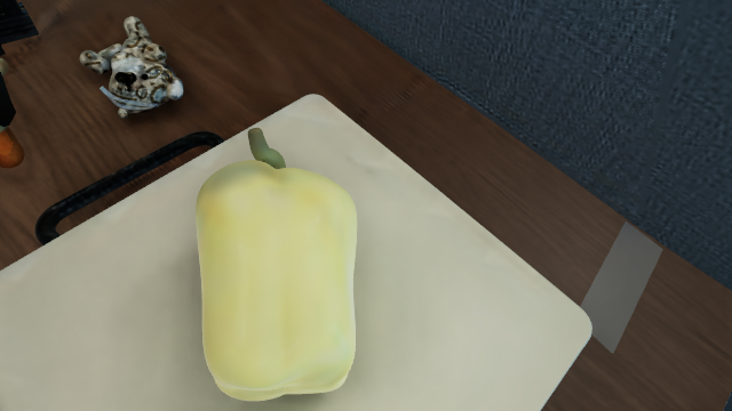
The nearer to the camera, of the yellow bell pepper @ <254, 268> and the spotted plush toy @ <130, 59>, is the yellow bell pepper.
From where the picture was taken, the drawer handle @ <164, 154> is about 25.5 centimetres away.
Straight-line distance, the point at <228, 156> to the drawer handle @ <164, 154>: 9.7 centimetres.
